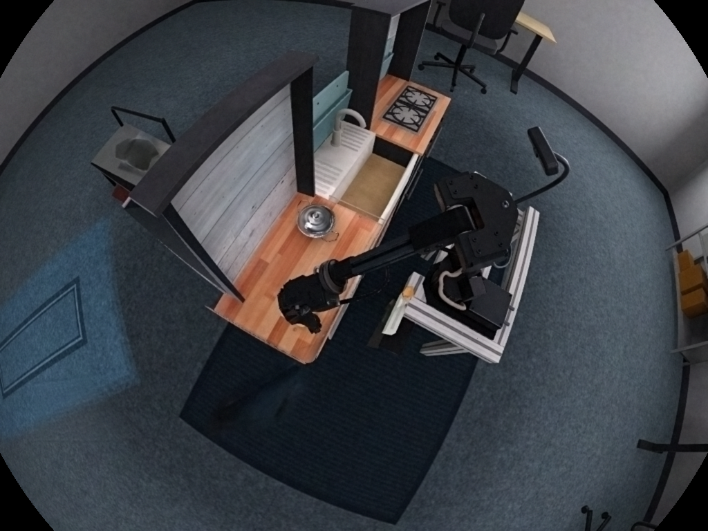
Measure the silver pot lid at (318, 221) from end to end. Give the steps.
Actual span ≈ 9.1 cm
Opposite edges: (297, 221), (335, 221)
Span in pixels = 335 - 297 = 38 px
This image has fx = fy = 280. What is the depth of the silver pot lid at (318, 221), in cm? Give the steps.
Distance = focal length · actual span / span in pixels = 280 · 9.1 / 38 = 67.1 cm
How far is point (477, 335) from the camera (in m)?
0.574
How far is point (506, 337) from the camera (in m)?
0.575
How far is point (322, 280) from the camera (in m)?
0.348
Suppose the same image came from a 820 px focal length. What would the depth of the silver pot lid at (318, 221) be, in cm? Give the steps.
Distance = focal length · actual span / span in pixels = 820 · 9.1 / 38 = 196.4 cm
